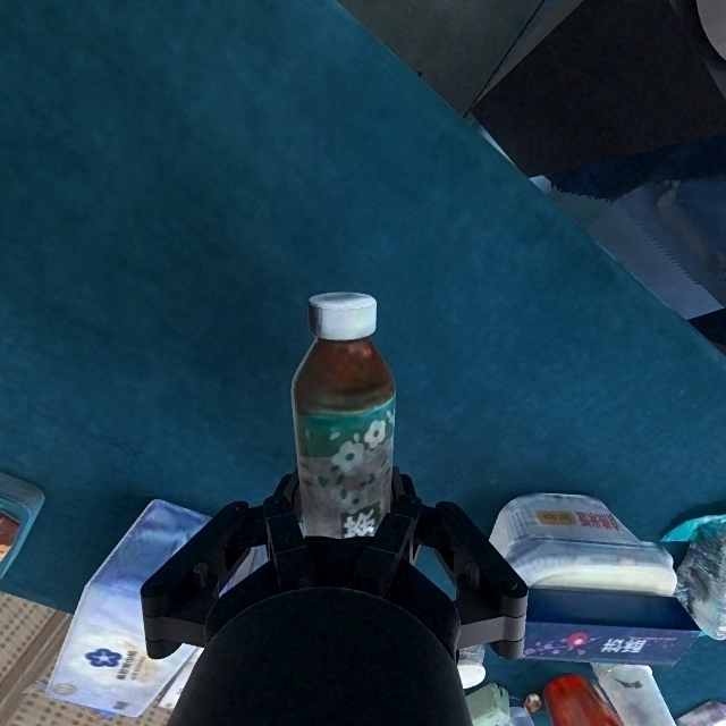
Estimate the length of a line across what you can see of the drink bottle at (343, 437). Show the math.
Real size: about 4.9 cm
Edge pixels: (294, 437), (393, 437)
Apparent size = 393 - 294 = 99 px
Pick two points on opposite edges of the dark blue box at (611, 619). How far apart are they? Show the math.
Real size: about 6.7 cm
Edge pixels: (609, 663), (613, 593)
Apparent size = sqrt((613 - 609)^2 + (663 - 593)^2) = 70 px
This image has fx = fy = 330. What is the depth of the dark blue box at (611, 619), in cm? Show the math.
Depth = focal length * real size / apparent size = 330 * 6.7 / 70 = 31.6 cm
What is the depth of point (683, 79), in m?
0.243
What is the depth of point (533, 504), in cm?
35.5
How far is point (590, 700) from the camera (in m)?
0.494
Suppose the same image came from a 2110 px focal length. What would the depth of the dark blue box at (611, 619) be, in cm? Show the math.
Depth = focal length * real size / apparent size = 2110 * 6.7 / 70 = 202.0 cm
